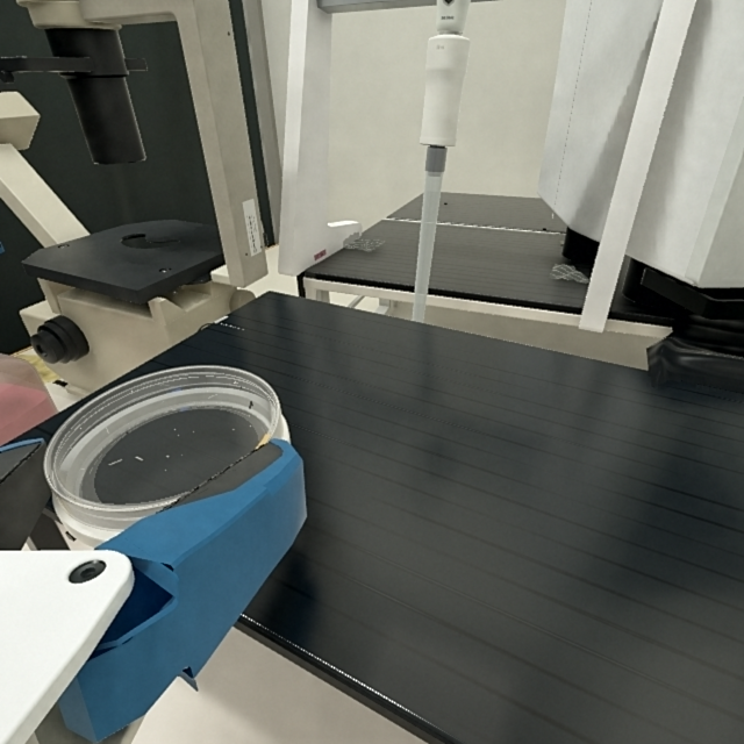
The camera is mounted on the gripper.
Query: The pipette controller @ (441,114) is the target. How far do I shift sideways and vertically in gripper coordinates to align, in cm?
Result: Right 13.0 cm and up 15.6 cm.
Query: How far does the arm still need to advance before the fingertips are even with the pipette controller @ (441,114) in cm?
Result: About 19.3 cm.
